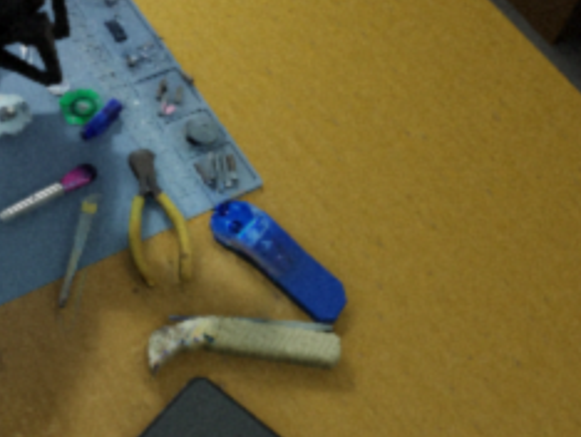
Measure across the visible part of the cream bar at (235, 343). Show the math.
Physical span ≈ 13.5 cm
Opposite edges: (149, 349), (339, 338)
Apparent span = √((339 − 149)² + (349 − 338)²) = 190 px
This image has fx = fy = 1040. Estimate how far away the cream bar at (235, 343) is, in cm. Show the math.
Distance = focal length × physical span / apparent span = 1040 × 13.5 / 190 = 73.9 cm
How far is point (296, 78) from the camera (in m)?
0.891
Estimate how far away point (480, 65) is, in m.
0.926
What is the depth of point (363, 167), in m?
0.845
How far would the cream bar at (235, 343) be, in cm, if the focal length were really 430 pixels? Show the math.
Distance = focal length × physical span / apparent span = 430 × 13.5 / 190 = 30.6 cm
